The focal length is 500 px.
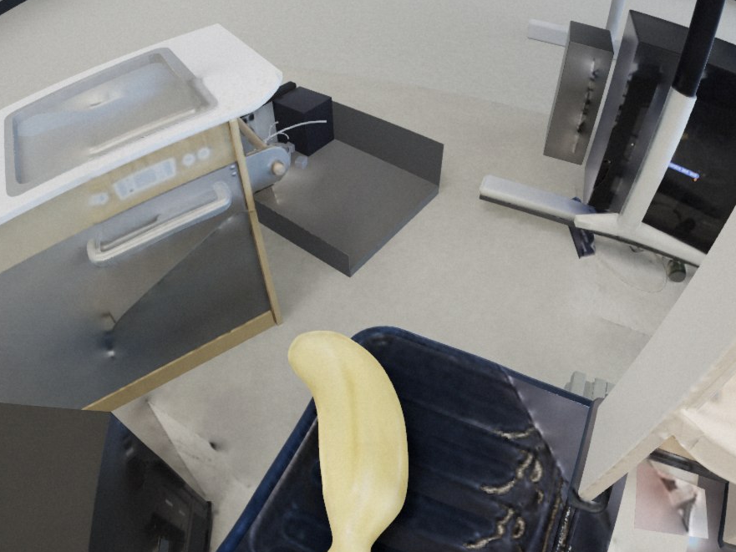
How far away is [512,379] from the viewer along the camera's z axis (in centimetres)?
20.6

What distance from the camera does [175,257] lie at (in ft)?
2.101

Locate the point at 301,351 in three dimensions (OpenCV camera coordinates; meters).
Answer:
(-0.026, 0.029, 0.190)

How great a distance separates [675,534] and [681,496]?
0.68 inches

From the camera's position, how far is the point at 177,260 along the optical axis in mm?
646

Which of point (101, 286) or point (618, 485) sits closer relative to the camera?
point (618, 485)

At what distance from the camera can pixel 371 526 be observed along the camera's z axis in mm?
145

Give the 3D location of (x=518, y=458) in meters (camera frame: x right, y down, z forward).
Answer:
(0.060, 0.072, 0.183)

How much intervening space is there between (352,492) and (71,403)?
0.723 meters

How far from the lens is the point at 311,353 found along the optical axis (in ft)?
0.612

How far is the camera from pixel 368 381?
17.4 centimetres

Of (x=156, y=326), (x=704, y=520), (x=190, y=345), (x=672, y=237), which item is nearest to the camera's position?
(x=704, y=520)

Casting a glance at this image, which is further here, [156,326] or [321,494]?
[156,326]

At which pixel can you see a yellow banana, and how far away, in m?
(360, 502), 0.146 m

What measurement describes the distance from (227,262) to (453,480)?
23.17 inches

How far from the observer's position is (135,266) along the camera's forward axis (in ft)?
1.990

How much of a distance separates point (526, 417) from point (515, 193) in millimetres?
853

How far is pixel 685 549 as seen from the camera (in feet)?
0.493
